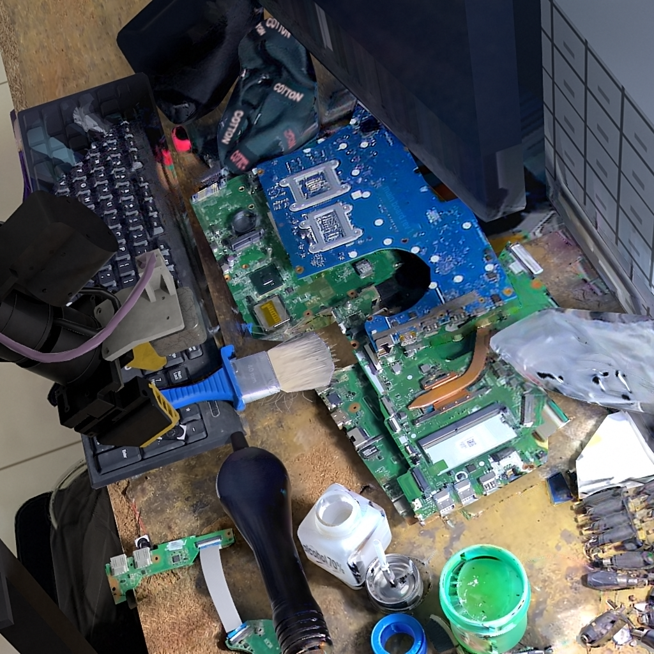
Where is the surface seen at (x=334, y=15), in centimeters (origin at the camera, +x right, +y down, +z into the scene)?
(0.7, -26.7, 113.9)

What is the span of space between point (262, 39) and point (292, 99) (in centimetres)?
9.3

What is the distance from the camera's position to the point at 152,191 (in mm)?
1256

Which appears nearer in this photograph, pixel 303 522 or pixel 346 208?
pixel 303 522

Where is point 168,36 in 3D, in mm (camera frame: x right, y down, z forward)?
(-164, -300, 1374)

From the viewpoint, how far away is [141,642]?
1.65 metres

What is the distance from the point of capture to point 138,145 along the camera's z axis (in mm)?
1291

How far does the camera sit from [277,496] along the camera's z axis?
1.05 metres

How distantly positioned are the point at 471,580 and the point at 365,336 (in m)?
0.26

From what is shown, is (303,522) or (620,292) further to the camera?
(620,292)

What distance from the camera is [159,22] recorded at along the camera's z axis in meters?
1.38

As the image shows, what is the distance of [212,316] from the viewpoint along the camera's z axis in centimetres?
117.4

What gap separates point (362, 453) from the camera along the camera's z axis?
3.523 ft

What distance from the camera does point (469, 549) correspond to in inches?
37.90

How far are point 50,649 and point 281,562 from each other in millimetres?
401

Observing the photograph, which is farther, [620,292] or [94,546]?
[94,546]

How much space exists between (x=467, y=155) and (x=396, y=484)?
0.27m
